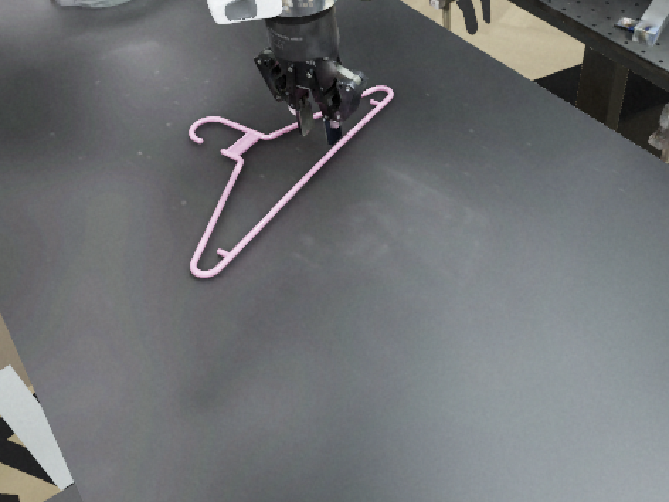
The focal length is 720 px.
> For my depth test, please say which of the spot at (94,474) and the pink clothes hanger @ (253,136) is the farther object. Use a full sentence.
Of the spot at (94,474) and the pink clothes hanger @ (253,136), the one farther from the camera is the pink clothes hanger @ (253,136).
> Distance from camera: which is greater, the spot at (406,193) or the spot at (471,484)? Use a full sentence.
Given the spot at (406,193) and the spot at (471,484), the farther one from the lens is the spot at (406,193).
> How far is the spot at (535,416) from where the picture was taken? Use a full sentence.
In this image, the depth of the spot at (535,416) is roughly 0.646 m.
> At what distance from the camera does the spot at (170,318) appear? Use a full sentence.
The image puts the spot at (170,318) at a depth of 0.771 m.
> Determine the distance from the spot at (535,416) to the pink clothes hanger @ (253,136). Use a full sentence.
The distance of the spot at (535,416) from the pink clothes hanger @ (253,136) is about 0.507 m.
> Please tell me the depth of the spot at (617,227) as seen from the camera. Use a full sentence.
From the viewpoint of this photo, the spot at (617,227) is 0.776 m away.
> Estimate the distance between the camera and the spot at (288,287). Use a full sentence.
The estimated depth of the spot at (288,287) from the camera is 0.779 m.
